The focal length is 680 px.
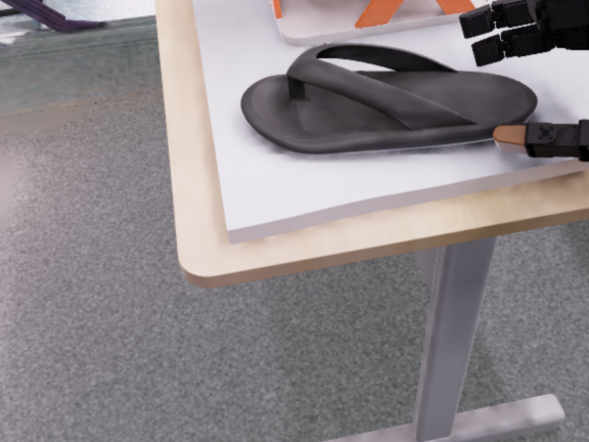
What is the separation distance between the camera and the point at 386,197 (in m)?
0.61

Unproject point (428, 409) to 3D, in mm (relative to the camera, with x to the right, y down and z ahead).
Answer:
(196, 275, 981)

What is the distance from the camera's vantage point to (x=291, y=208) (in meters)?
0.60

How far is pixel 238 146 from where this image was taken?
66.6 centimetres

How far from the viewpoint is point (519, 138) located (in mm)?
590

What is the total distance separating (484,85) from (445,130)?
0.08 meters

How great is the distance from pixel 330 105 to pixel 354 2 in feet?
0.71

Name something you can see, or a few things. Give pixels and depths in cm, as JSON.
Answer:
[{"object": "black flip flop", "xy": [319, 115], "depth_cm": 66.4}]

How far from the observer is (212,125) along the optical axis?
0.69 metres

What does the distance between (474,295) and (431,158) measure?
0.23m

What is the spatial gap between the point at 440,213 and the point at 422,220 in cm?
1.9

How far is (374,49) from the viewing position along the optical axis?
2.208 feet

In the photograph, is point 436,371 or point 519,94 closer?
point 519,94

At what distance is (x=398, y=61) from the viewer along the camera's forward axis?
68.1 cm

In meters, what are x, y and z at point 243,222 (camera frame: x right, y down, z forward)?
(-0.044, 0.001, 0.594)

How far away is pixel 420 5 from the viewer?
81.0 centimetres

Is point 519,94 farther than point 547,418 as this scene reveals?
No

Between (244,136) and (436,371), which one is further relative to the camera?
(436,371)
